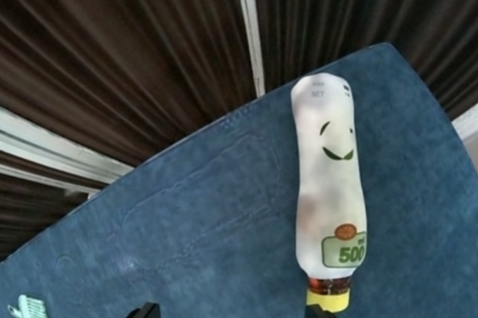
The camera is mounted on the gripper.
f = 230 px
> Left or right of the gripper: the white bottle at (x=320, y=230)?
Confirmed: right.
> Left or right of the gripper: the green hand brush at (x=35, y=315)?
Confirmed: left.
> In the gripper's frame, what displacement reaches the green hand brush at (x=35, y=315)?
Move the gripper 38.2cm to the left, 18.7cm down and 14.5cm forward.
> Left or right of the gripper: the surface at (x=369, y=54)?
Confirmed: right.
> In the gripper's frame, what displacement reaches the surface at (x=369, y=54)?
In the end effector's own frame, reaching the surface at (x=369, y=54) takes a move of 18.4cm to the right, 25.4cm up and 10.6cm forward.
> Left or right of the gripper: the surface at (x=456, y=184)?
Confirmed: right.
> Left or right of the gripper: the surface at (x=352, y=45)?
Confirmed: right.
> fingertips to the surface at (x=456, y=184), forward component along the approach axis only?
7.1cm more.
